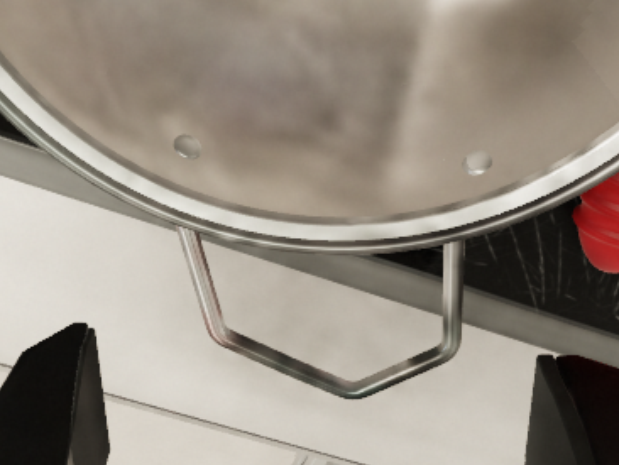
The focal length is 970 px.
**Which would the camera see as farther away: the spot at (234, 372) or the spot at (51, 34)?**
the spot at (234, 372)

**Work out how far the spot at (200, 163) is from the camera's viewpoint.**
12.1 centimeters

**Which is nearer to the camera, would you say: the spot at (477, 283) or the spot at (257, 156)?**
the spot at (257, 156)

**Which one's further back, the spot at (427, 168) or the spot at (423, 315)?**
the spot at (423, 315)

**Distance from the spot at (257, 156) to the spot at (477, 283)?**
5.5 centimeters

